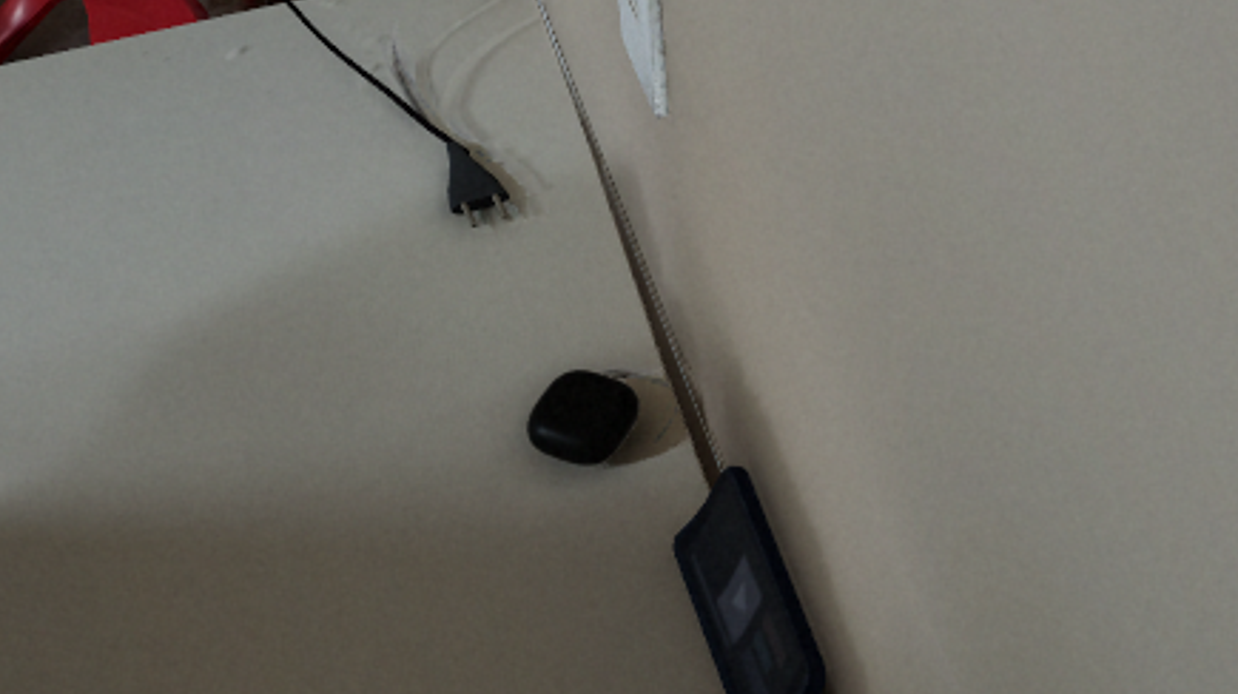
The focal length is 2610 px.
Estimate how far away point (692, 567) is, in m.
1.314
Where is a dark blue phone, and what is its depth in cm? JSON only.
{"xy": [769, 669], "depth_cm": 123.6}
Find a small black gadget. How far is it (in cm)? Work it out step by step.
Location: (599, 428)
Opposite edges: (535, 401), (628, 432)
Size in pixels = sqrt((628 - 535)**2 + (432 - 401)**2) = 98 px
Physical size ~ 5.3 cm
Distance = focal length * physical size / size in pixels = 2610 * 5.3 / 98 = 141.2 cm
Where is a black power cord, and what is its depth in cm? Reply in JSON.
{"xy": [468, 186], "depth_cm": 155.6}
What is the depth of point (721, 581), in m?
1.291
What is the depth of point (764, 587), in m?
1.250
